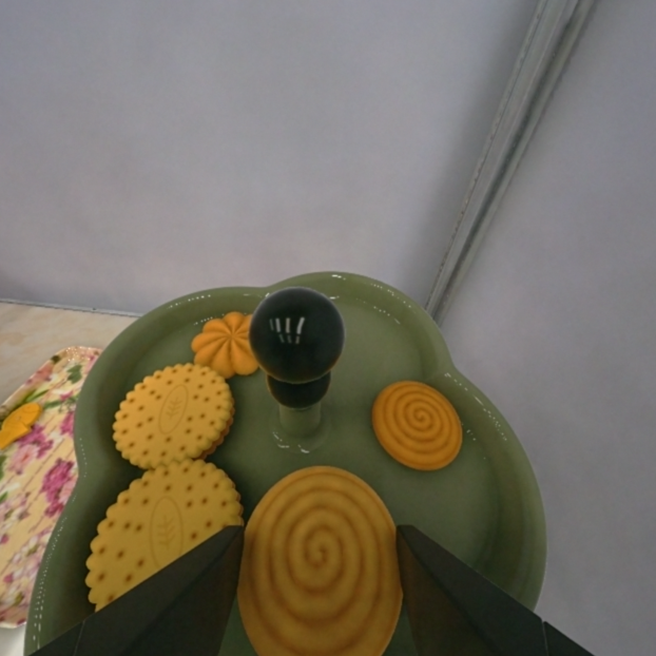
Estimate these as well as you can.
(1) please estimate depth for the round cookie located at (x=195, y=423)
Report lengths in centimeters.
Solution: ~11.4 cm
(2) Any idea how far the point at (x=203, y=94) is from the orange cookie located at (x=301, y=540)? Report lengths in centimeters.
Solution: ~39.4 cm
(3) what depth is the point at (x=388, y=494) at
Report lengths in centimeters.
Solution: ~11.3 cm
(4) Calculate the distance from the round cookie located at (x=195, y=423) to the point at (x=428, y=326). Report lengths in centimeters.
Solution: ~13.0 cm
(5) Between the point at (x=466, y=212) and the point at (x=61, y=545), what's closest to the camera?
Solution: The point at (x=61, y=545)
